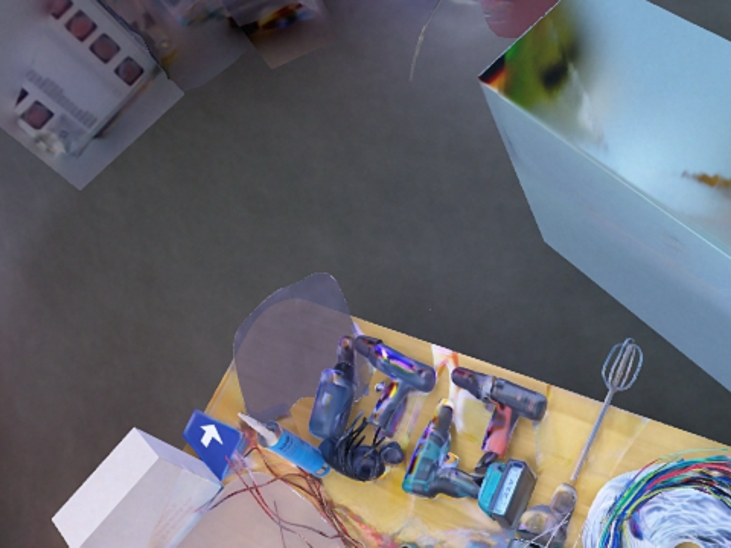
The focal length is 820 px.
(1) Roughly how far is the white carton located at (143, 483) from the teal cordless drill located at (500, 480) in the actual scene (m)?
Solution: 0.64
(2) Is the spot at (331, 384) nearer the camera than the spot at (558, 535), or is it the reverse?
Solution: spot at (558, 535)
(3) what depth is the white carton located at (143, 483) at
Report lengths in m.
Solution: 1.48
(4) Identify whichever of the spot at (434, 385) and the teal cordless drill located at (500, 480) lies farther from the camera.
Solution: spot at (434, 385)
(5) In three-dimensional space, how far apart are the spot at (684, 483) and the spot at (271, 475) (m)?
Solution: 0.79
